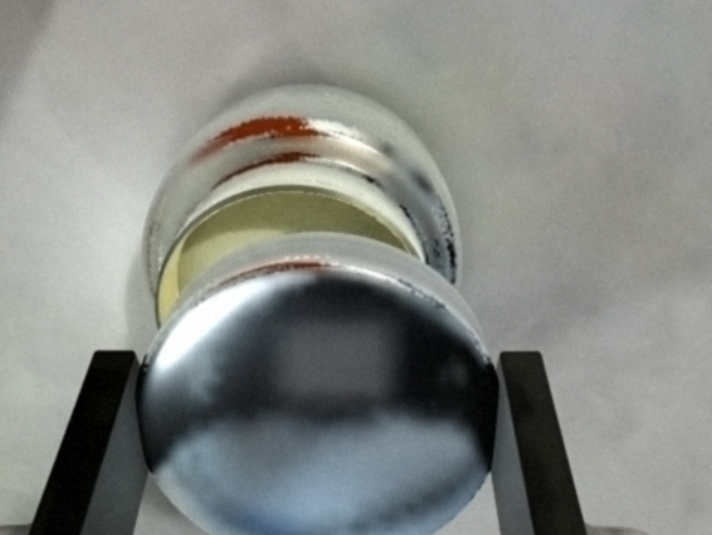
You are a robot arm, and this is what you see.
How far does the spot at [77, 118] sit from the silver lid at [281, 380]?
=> 11.4 cm
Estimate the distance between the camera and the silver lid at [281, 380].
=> 10.3 cm
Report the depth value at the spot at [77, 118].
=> 17.5 cm
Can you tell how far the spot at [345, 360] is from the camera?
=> 10.2 cm
